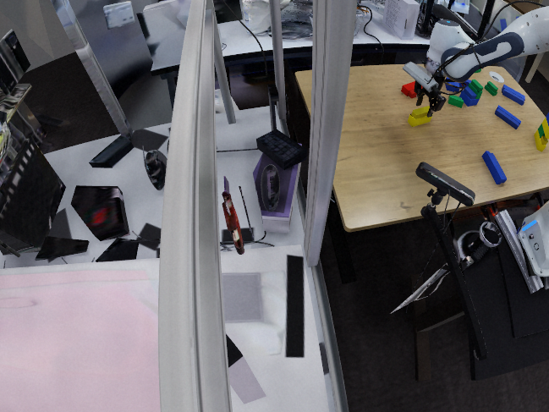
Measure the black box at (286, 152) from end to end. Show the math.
Physical span ≈ 14.8 cm
Opposite edges: (264, 134), (299, 163)
Span in the image = √((299 − 264)² + (163 − 134)²) = 45 px
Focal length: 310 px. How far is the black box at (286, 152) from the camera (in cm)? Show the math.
Depth = focal length × physical span ÷ span in the image = 310 × 14.8 ÷ 45 = 102.0 cm
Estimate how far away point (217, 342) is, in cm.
31.6
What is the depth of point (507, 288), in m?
0.71
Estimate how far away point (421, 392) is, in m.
1.14
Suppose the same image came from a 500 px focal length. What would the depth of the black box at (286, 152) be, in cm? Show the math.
Depth = focal length × physical span ÷ span in the image = 500 × 14.8 ÷ 45 = 164.4 cm
